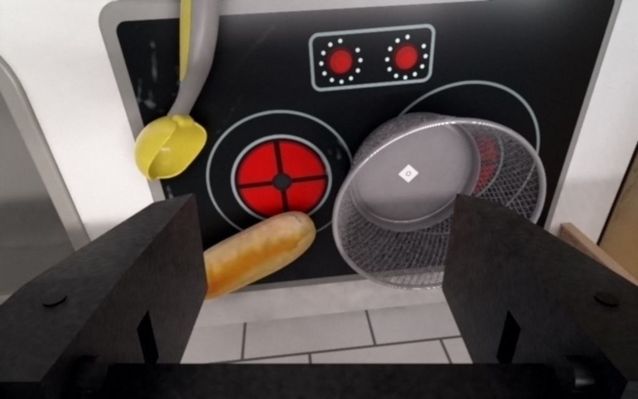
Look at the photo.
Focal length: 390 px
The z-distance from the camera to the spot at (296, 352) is 312 mm.
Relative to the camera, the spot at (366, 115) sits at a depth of 249 mm.
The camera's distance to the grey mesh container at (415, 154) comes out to 265 mm.
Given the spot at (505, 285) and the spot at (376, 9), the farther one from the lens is the spot at (376, 9).
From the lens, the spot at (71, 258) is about 57 mm away.
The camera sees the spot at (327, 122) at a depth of 250 mm.
